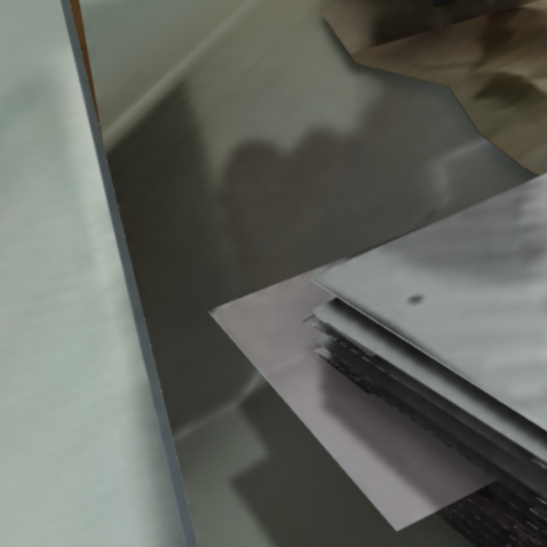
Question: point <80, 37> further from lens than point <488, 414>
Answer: yes

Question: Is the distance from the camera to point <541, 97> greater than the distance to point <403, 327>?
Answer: yes

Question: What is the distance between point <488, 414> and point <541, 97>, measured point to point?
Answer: approx. 255 mm

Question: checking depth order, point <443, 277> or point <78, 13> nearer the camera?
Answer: point <443, 277>

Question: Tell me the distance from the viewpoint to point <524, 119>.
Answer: approx. 494 mm

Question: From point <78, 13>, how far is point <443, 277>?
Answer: approx. 1377 mm

